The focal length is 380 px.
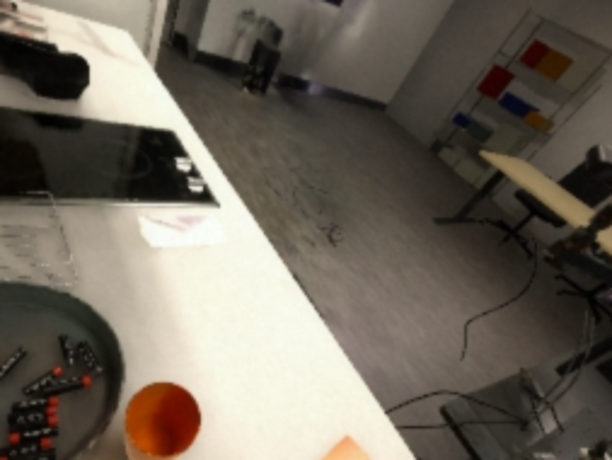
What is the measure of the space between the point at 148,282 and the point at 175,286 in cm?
4.3

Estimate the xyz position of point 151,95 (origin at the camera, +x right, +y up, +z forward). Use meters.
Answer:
(-0.475, 0.364, 1.070)

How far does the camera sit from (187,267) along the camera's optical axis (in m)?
0.62

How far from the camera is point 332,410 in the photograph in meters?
0.55

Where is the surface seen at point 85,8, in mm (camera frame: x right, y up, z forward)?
(-815, 753, 1322)

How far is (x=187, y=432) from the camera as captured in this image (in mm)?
369

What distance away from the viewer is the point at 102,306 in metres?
0.48

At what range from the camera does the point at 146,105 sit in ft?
3.32

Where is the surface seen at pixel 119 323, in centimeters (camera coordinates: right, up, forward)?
(-27.4, -13.6, 47.6)

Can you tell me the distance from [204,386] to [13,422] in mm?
220

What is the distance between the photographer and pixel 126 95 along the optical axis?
1.00 metres

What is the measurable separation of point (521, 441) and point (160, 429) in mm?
799

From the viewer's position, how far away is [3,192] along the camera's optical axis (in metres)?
0.54

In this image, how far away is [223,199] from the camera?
0.84 m

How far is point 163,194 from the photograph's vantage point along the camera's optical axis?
2.426 ft
